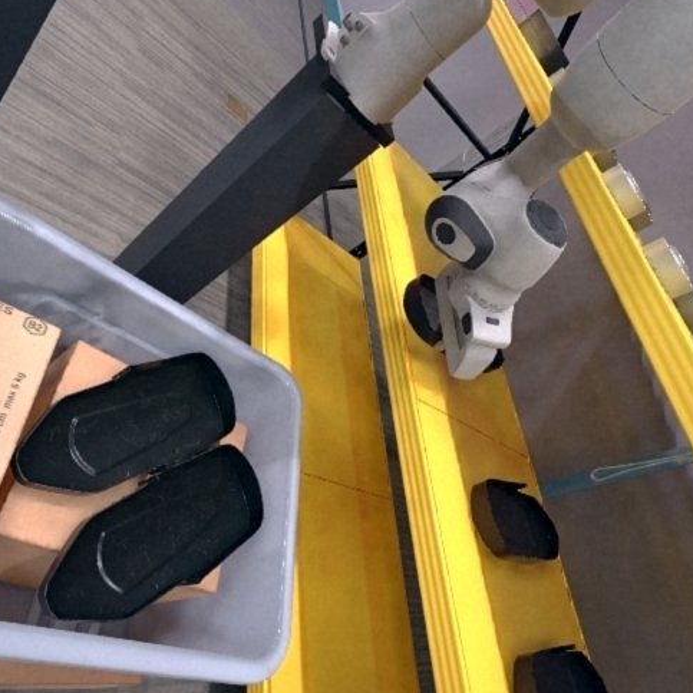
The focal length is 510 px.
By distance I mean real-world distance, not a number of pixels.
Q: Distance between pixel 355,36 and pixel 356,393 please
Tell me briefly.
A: About 98.8 cm, straight-line.
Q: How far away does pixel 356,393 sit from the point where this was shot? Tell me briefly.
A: About 158.6 cm.
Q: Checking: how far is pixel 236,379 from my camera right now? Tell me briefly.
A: Maybe 85.4 cm.
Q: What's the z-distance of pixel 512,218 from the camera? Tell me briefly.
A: Estimated at 66.9 cm.
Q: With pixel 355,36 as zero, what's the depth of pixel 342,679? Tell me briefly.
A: The gap is 23.9 cm.
